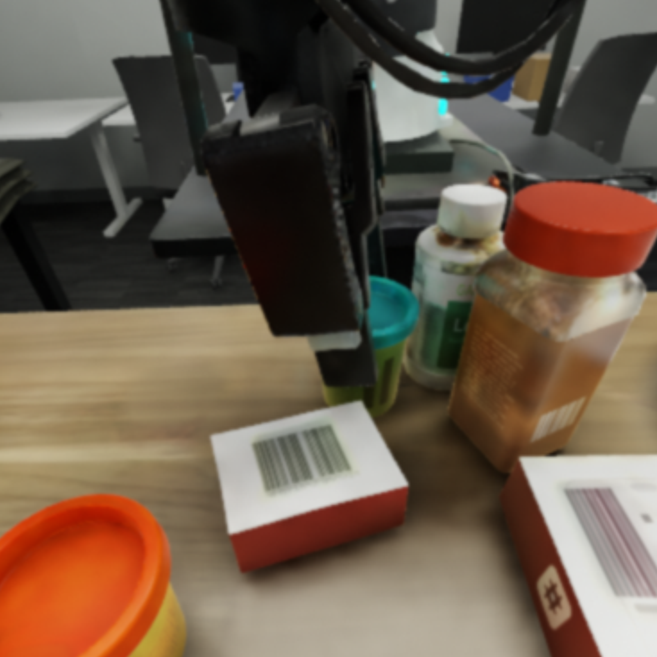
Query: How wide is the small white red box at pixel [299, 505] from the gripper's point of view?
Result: 6.3 centimeters
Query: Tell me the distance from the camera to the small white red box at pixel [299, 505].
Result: 14.8 centimeters
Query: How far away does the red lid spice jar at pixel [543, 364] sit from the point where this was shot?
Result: 14.9 centimeters
